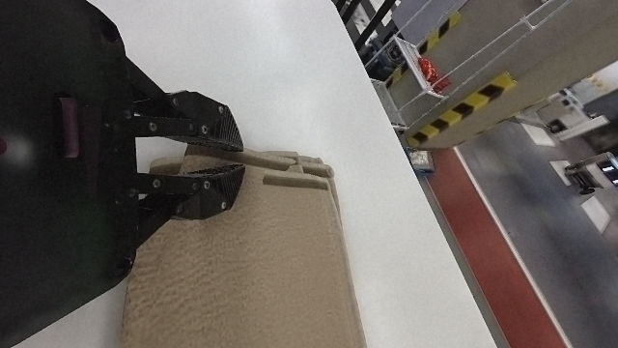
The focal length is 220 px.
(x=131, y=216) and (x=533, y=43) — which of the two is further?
(x=533, y=43)

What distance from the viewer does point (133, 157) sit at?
70 millimetres

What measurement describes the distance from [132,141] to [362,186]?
10.43 inches

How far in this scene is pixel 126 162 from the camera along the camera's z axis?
0.067 m

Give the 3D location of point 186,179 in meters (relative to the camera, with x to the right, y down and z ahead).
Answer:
(-0.063, 0.003, 0.113)

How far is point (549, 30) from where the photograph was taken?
125.3cm

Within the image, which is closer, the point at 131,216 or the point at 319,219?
the point at 131,216

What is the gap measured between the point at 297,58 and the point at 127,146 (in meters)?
0.343

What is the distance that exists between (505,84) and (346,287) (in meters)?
1.855

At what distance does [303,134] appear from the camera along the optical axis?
0.948 feet

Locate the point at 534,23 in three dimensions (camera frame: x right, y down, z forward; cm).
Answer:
(133.9, -89.2, 130.5)

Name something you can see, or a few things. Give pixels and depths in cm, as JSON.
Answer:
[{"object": "snack bag", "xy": [431, 77], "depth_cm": 161.7}, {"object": "rack", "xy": [407, 49], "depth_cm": 168.4}, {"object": "long black bar", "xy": [364, 35], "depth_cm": 175.4}]

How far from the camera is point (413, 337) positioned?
23.5 centimetres

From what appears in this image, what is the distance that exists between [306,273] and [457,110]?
1.928 m

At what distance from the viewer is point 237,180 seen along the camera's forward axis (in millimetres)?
174

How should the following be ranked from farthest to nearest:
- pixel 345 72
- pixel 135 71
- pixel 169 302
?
pixel 345 72 → pixel 169 302 → pixel 135 71

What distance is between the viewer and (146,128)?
0.296ft

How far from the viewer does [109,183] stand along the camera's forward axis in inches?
2.46
